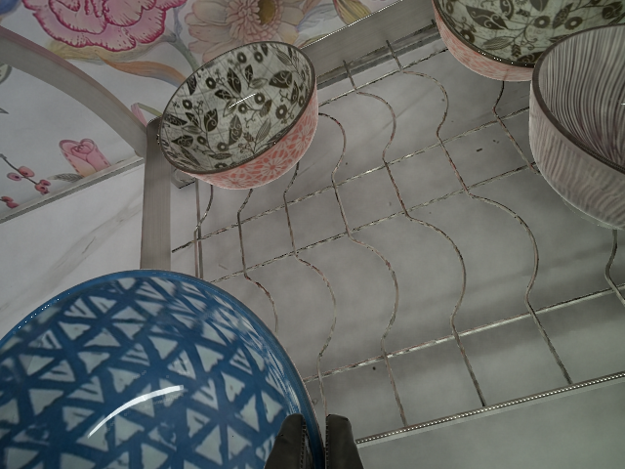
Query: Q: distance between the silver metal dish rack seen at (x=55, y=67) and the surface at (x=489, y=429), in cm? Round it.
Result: 35 cm.
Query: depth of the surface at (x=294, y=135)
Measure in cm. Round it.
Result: 23 cm.
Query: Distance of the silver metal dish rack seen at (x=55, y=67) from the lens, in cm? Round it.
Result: 26 cm.
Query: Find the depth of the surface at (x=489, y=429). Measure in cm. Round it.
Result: 21 cm.
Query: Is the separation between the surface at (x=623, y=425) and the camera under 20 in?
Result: Yep.
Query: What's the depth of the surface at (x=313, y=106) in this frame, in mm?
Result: 240 mm.
